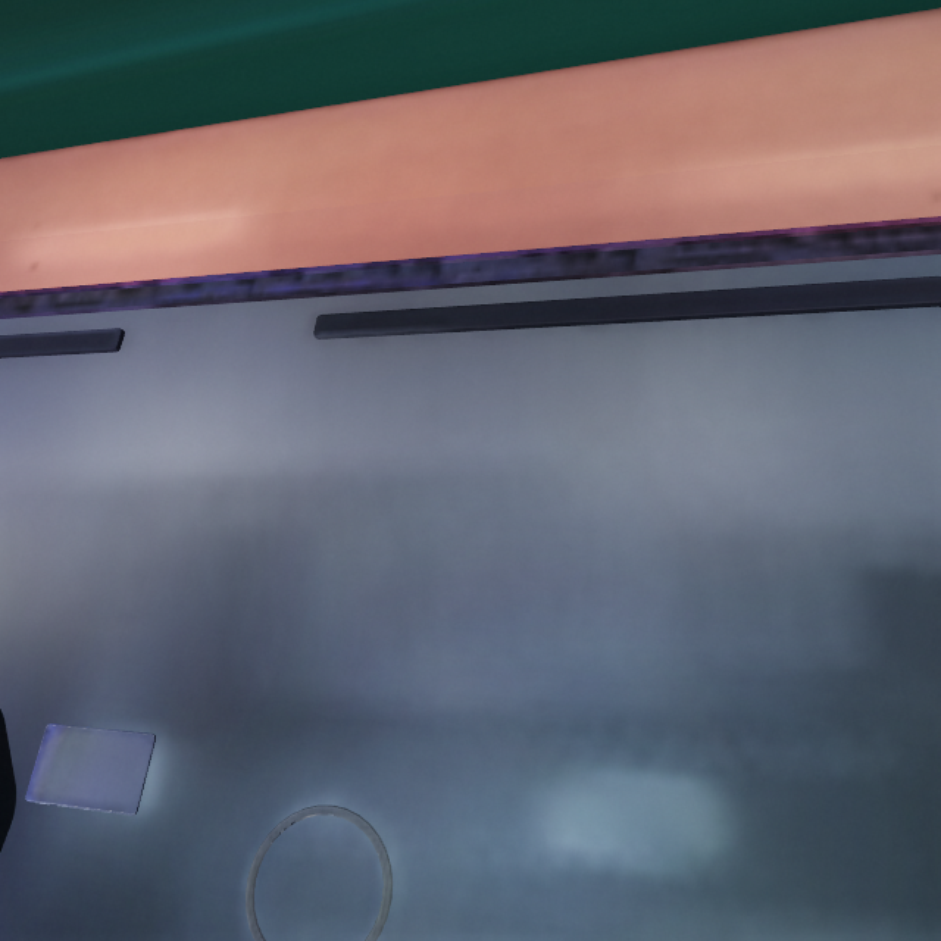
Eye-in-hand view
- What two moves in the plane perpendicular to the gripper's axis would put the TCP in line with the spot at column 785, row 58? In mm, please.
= right by 50, up by 57
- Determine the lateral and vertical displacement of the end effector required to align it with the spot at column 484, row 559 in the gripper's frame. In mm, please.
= left by 5, down by 18
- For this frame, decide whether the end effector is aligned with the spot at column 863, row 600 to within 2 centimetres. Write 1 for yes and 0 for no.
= 0
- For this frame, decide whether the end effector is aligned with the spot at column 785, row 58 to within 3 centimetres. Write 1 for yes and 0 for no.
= 0
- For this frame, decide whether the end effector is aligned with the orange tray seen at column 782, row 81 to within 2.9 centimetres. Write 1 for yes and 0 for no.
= 0
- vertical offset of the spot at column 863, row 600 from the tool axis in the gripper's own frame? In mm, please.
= down by 15
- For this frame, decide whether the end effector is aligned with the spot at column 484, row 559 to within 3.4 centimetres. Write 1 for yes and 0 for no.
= 1
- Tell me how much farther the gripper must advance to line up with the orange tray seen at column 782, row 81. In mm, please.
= 128
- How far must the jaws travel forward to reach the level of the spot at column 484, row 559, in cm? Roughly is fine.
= 8
